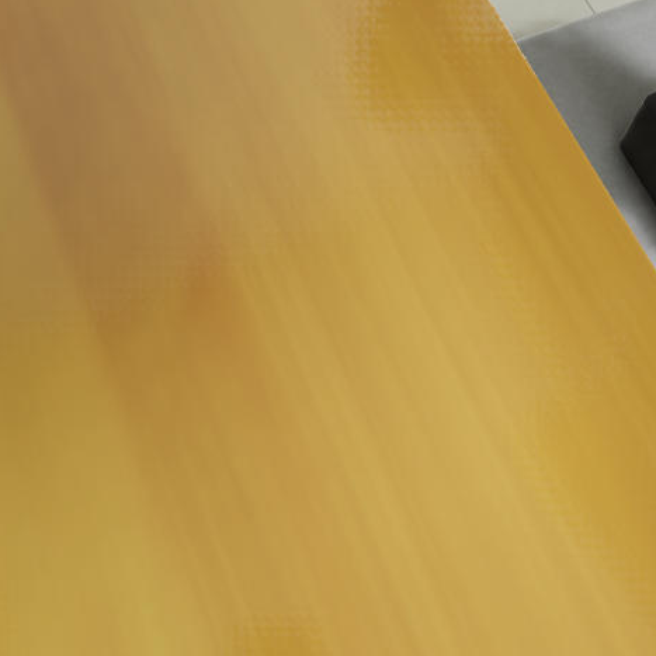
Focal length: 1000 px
For this image, determine the depth of the point at 537,521. Measure in centimetres. approx. 25.4 centimetres
depth of the point at 186,17
Measure in centimetres. approx. 30.6 centimetres
Between the point at 326,503 and the point at 177,70, which is further from where the shot was taken? the point at 177,70
dist the point at 326,503 to the point at 587,365 (centimetres)? approx. 7.9 centimetres
Which one's further back, the point at 343,21 or the point at 159,349? the point at 343,21
